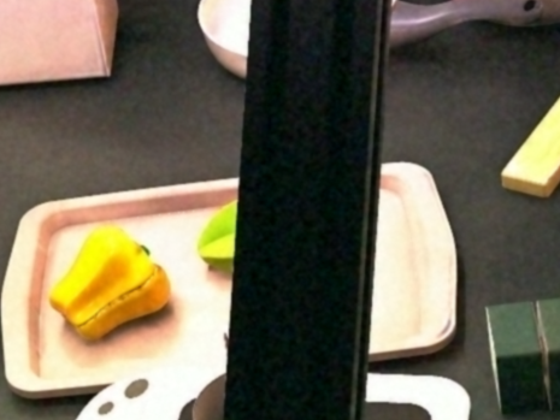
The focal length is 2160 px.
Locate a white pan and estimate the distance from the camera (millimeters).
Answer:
(404, 17), 1211 millimeters

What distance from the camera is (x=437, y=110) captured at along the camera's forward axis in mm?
1188

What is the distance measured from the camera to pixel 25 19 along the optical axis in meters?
1.220

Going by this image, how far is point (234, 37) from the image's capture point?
126.3cm

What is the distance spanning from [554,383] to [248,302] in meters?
0.354

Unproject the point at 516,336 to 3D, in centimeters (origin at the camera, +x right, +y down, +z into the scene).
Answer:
(10.7, 5.7, 98.0)

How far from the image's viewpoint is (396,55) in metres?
1.234

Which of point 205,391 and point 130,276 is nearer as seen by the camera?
point 205,391

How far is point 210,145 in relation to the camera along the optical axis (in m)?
1.188

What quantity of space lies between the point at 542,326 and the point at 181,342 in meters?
0.184

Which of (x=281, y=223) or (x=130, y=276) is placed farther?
(x=130, y=276)

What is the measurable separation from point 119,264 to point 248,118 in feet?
1.302

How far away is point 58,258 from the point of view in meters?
1.121

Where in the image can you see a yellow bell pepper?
[104,272]

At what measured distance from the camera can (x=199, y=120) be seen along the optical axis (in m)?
1.207

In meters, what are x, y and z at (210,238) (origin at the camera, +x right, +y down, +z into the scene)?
(-0.035, 0.014, 1.084)

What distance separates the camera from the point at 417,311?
1055mm

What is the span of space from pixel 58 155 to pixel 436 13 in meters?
0.224

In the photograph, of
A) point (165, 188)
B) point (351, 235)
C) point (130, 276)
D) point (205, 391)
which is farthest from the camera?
point (165, 188)
